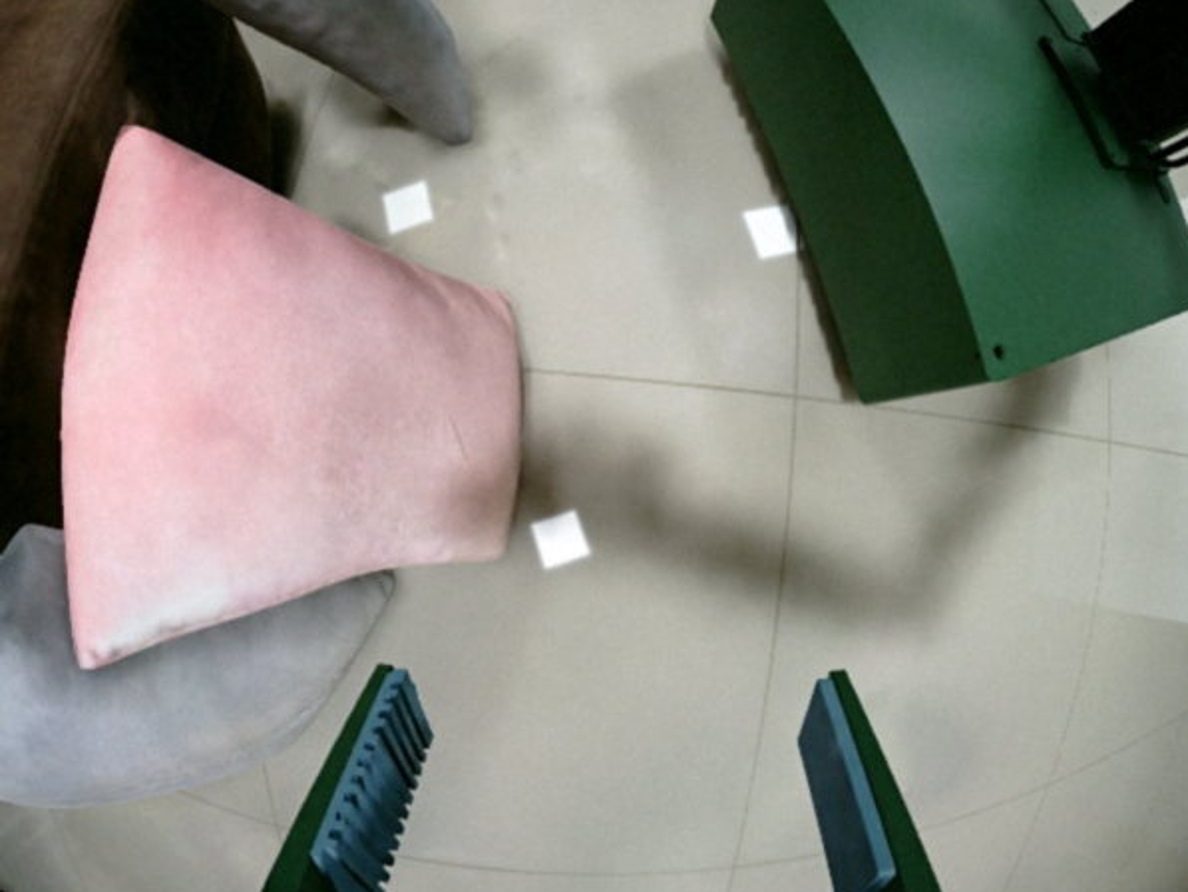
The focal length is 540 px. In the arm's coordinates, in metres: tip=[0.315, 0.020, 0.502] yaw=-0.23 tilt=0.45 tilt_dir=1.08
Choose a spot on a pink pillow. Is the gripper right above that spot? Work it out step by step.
Pink pillow: pixel (229, 425)
Where the gripper would land: (576, 515)
Gap right in the image ≈ -0.180 m
Gap up in the image ≈ 0.070 m
Image right, in the arm's axes = (cos(yaw), sin(yaw)) = (cos(-0.23), sin(-0.23)) = (0.974, -0.228)
Image up, in the arm's axes = (-sin(yaw), cos(yaw)) = (0.228, 0.974)
Move = gap right · image right + gap up · image up = -0.180 · (0.974, -0.228) + 0.070 · (0.228, 0.974) = (-0.159, 0.109) m
Target = tip + move = (0.315, 0.020) + (-0.159, 0.109) = (0.156, 0.129) m
Length of the move = √((-0.159)² + 0.109²) = 0.193 m
Lined up (within 0.02 m)? 0.193 ≥ 0.02, so no
